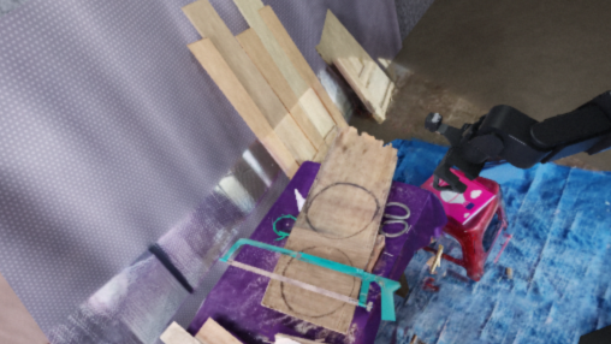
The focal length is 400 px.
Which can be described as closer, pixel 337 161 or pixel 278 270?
pixel 278 270

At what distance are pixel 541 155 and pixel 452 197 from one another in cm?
78.9

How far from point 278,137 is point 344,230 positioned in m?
0.69

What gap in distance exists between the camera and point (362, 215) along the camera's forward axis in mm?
1084

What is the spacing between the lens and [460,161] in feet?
2.40

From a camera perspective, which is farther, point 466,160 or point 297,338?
point 297,338

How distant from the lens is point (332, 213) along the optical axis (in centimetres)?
111.6

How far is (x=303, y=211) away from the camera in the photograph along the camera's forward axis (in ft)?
3.77

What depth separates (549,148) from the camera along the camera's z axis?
2.066 ft

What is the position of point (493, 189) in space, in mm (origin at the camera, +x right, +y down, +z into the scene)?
(662, 62, 1390)

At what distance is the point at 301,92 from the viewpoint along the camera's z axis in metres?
1.76

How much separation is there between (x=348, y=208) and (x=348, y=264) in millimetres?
167

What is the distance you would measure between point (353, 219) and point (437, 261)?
0.46 metres

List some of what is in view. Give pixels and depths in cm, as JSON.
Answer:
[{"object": "brown wooden board", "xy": [356, 165], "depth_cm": 119.9}, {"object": "teal hacksaw", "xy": [387, 312], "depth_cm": 89.9}, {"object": "red plastic stool", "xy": [474, 233], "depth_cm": 133.3}]

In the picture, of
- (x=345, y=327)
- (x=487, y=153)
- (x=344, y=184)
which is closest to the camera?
(x=487, y=153)

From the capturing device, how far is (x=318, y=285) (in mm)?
994

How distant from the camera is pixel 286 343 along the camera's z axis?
3.159 ft

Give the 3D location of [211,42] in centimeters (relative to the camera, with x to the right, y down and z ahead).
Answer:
(-33.2, -45.5, 142.0)
